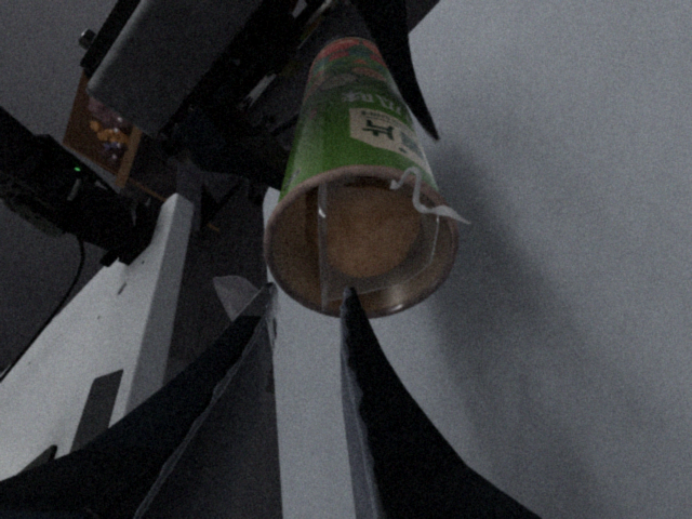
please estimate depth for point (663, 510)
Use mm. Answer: 131 mm
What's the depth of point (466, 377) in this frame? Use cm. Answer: 20.2 cm
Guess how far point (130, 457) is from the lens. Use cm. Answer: 6.1 cm
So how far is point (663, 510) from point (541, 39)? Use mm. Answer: 297 mm
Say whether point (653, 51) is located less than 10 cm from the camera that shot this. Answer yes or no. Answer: no
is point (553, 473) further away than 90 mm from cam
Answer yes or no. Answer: yes
